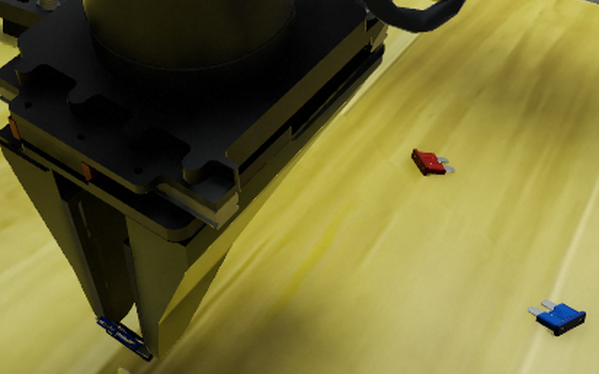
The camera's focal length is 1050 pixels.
### What's the range from the camera to the blue fuse at [131, 336]? No need to be exact.
Approx. 34 centimeters

### Estimate depth: point [550, 284]. No need to be exact.
Approx. 47 centimeters

### I need to know: is point [387, 76] nearer the camera than point [351, 303] is? True or false?
False

### From this vantage point, how far off is point [124, 207]? No need to be exact.
Approx. 28 centimeters

### How do point [576, 76] and point [230, 118] compare, which is closer to the camera?
Point [230, 118]

### From the camera, how far is point [233, 344]? No need to be exact.
Approx. 41 centimeters

